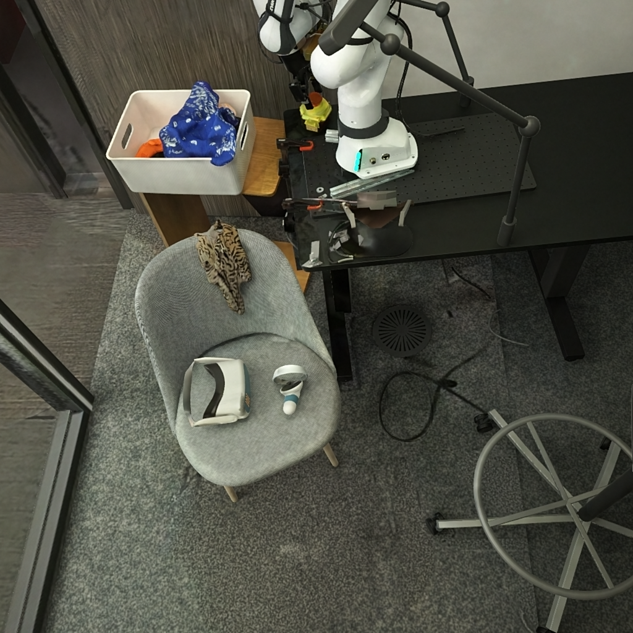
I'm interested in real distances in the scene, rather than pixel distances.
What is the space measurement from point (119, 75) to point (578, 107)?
1.482 meters

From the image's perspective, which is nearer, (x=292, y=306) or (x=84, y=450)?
(x=292, y=306)

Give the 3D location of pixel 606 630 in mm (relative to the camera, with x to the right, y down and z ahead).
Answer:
(850, 923, 1829)

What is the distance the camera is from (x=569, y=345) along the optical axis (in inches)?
86.38

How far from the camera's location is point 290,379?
1773 mm

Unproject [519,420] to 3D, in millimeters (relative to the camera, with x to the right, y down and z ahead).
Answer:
(618, 317, 1895)

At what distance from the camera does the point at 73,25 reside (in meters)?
1.967

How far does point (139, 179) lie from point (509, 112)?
1.152 meters

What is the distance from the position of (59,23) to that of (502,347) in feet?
6.108

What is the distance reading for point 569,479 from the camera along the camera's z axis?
2055 millimetres

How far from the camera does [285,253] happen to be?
257.0 centimetres

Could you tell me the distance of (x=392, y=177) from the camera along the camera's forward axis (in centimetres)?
171.1

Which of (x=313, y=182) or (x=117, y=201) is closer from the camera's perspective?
(x=313, y=182)

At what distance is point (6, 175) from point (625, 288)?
2.661m

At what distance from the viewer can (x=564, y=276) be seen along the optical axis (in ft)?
7.173

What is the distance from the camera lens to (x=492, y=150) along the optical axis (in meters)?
1.739

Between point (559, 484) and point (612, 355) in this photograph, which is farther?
point (612, 355)
